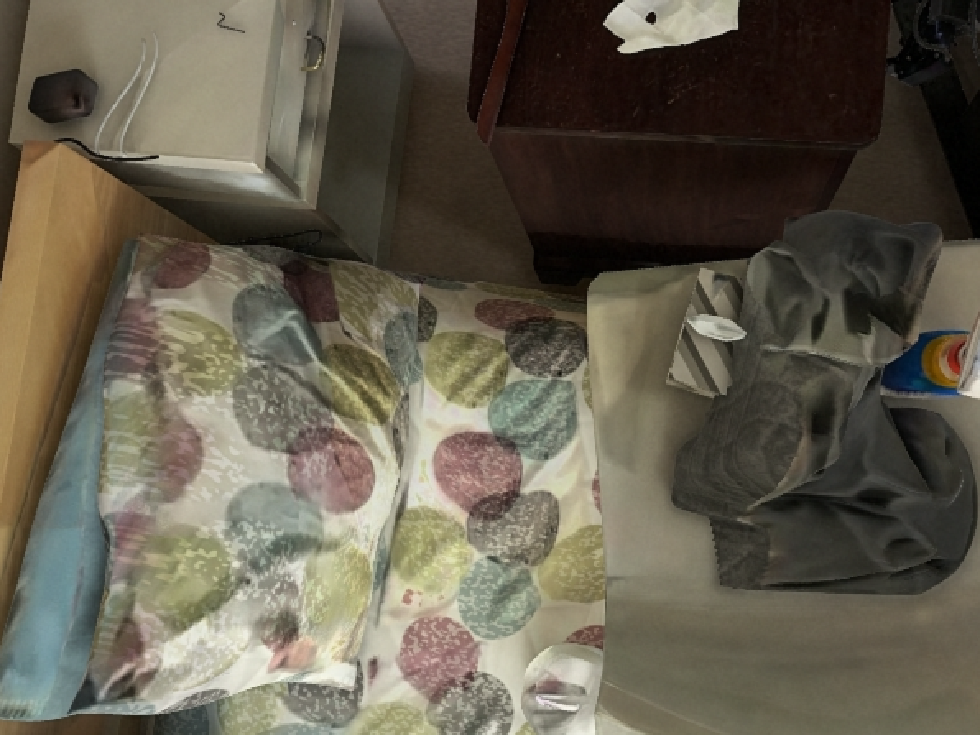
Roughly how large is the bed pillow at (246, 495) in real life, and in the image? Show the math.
True size ≈ 63.0 cm
Edge pixels: (225, 697), (272, 246)
Apparent size = √((272 − 225)² + (697 − 246)²) = 453 px
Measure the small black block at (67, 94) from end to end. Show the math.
True size ≈ 9.0 cm
Edge pixels: (28, 104), (98, 88)
Apparent size = √((98 − 28)² + (104 − 88)²) = 72 px
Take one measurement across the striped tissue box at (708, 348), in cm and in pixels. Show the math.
True size ≈ 12.1 cm
Edge pixels: (696, 392), (729, 274)
Apparent size = √((729 − 696)² + (392 − 274)²) = 123 px
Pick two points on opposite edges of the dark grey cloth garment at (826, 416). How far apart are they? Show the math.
True size ≈ 39.3 cm
Edge pixels: (821, 591), (834, 210)
Apparent size = √((834 − 821)² + (591 − 210)²) = 381 px
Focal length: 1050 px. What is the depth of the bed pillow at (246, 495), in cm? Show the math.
Distance from the camera = focal length × true size / apparent size = 1050 × 63.0 / 453 = 146.0 cm
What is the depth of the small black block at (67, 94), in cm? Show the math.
Distance from the camera = focal length × true size / apparent size = 1050 × 9.0 / 72 = 131.2 cm
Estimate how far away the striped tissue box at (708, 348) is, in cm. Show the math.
Distance from the camera = focal length × true size / apparent size = 1050 × 12.1 / 123 = 103.3 cm
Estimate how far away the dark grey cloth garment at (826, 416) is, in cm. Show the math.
Distance from the camera = focal length × true size / apparent size = 1050 × 39.3 / 381 = 108.3 cm
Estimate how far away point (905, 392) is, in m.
1.03
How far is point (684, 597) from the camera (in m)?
1.15
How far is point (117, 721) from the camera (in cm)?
169.7
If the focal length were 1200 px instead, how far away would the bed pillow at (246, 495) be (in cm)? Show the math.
Distance from the camera = focal length × true size / apparent size = 1200 × 63.0 / 453 = 166.9 cm
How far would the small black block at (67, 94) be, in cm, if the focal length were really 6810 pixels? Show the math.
Distance from the camera = focal length × true size / apparent size = 6810 × 9.0 / 72 = 851.2 cm
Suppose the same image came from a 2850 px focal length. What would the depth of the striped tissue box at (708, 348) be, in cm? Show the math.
Distance from the camera = focal length × true size / apparent size = 2850 × 12.1 / 123 = 280.4 cm
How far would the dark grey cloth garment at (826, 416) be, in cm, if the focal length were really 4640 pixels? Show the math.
Distance from the camera = focal length × true size / apparent size = 4640 × 39.3 / 381 = 478.6 cm
